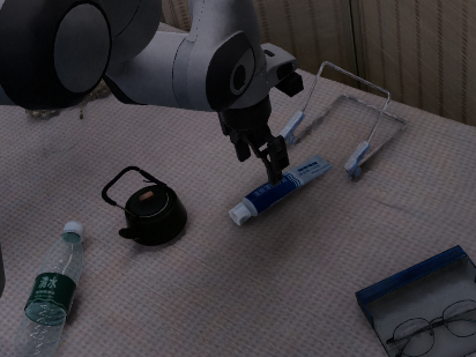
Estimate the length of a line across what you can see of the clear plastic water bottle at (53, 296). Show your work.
Physical size ≈ 6.1 cm
Edges: (31, 289), (72, 303)
Size in pixels = sqrt((72 - 31)^2 + (303 - 289)^2) = 43 px
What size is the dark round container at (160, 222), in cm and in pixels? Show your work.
Physical size ≈ 13.8 cm
Edges: (114, 177), (171, 240)
Size in pixels = sqrt((171 - 114)^2 + (240 - 177)^2) = 85 px
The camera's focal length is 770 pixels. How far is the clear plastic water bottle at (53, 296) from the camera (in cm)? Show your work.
Distance = focal length * physical size / size in pixels = 770 * 6.1 / 43 = 109.2 cm
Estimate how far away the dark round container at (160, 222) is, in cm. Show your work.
Distance = focal length * physical size / size in pixels = 770 * 13.8 / 85 = 125.0 cm
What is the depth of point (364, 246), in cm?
117.0
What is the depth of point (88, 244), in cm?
124.5
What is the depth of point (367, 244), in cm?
117.2
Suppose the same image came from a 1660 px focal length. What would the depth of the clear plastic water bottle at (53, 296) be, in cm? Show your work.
Distance = focal length * physical size / size in pixels = 1660 * 6.1 / 43 = 235.5 cm
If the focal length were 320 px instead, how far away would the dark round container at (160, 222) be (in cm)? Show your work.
Distance = focal length * physical size / size in pixels = 320 * 13.8 / 85 = 52.0 cm
